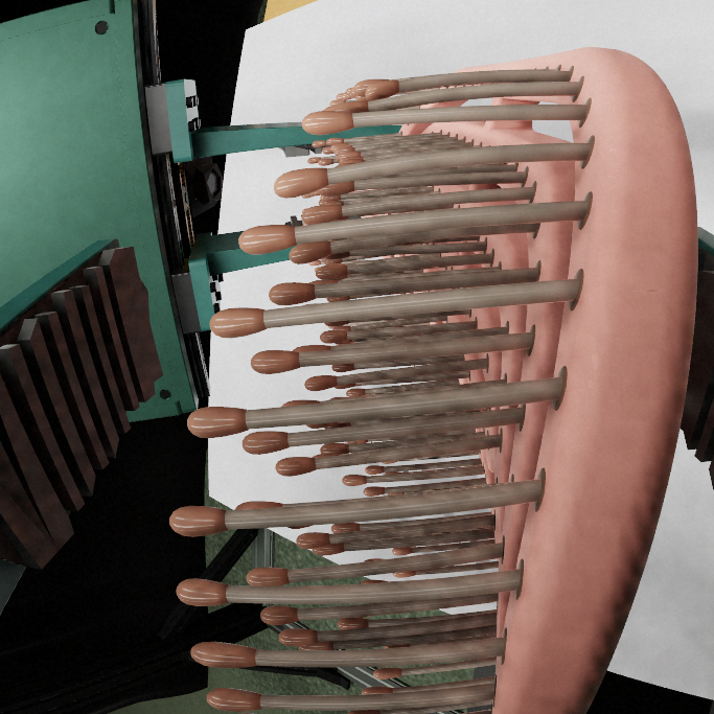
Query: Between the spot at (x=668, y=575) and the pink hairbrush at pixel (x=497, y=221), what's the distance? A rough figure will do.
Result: 33cm.
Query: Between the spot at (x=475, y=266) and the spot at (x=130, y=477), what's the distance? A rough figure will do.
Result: 170cm.
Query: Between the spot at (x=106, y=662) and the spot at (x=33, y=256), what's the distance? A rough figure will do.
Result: 138cm.
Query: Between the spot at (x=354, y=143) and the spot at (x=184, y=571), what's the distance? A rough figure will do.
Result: 187cm.
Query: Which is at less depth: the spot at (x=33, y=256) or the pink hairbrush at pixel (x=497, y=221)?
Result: The pink hairbrush at pixel (x=497, y=221).
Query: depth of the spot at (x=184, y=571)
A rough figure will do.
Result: 170cm.
